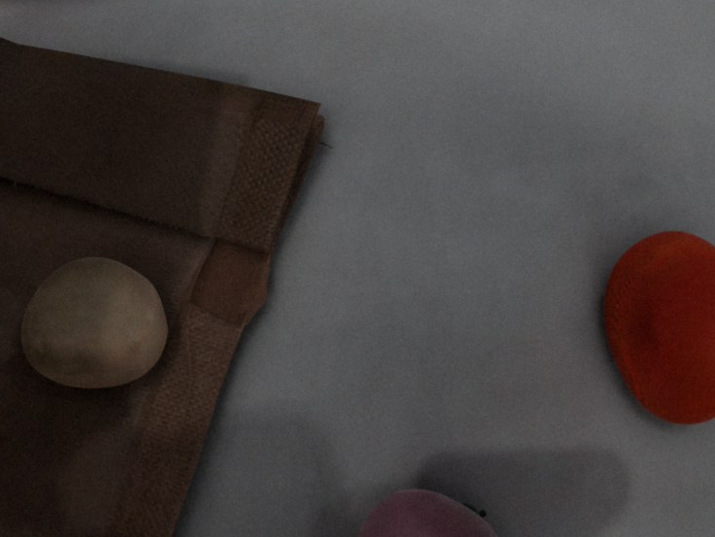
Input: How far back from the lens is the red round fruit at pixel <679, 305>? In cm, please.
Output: 24.0
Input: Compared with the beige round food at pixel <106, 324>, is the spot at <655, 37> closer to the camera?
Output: No
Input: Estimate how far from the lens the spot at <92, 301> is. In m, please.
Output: 0.215
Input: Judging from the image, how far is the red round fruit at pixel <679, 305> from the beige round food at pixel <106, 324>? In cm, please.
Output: 24.7
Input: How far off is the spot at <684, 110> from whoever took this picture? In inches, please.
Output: 13.3
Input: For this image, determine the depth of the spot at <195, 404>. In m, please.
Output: 0.246
